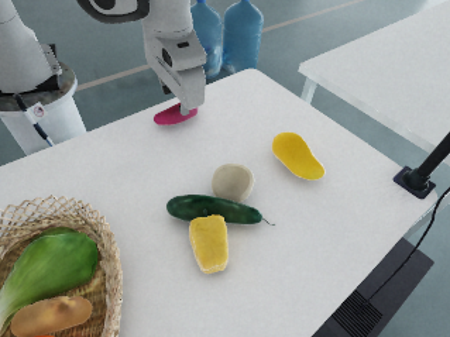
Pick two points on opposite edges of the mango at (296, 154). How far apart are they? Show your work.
True size: about 13.0 cm
Edges: (276, 134), (319, 178)
Apparent size = sqrt((319 - 276)^2 + (178 - 134)^2) = 62 px
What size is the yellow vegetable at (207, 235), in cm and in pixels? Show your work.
True size: about 10.3 cm
Edges: (205, 208), (211, 271)
Apparent size = sqrt((211 - 205)^2 + (271 - 208)^2) = 63 px
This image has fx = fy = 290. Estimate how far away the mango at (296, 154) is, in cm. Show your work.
Distance from the camera = focal length * true size / apparent size = 290 * 13.0 / 62 = 60.8 cm
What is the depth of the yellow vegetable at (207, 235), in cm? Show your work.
Distance from the camera = focal length * true size / apparent size = 290 * 10.3 / 63 = 47.4 cm
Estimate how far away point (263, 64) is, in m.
2.331
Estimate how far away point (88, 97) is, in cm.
189.3
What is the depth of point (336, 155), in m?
0.666
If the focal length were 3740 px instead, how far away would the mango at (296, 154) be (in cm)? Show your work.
Distance from the camera = focal length * true size / apparent size = 3740 * 13.0 / 62 = 784.2 cm
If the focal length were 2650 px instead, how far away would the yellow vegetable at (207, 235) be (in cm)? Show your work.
Distance from the camera = focal length * true size / apparent size = 2650 * 10.3 / 63 = 433.3 cm
